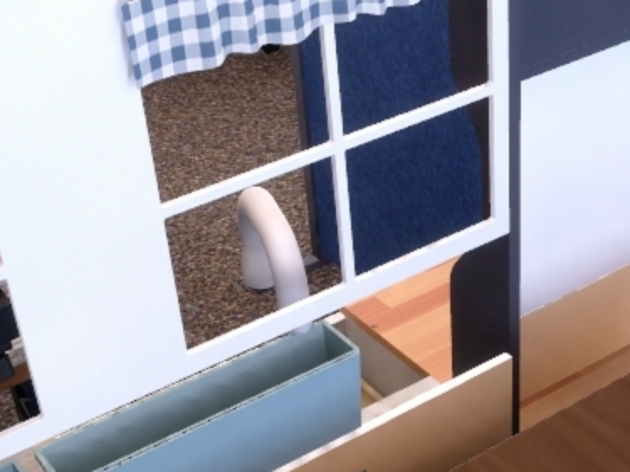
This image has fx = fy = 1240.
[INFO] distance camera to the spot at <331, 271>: 2.309m.
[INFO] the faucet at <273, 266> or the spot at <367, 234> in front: The faucet at <273, 266>.
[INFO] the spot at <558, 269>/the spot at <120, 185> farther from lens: The spot at <558, 269>.
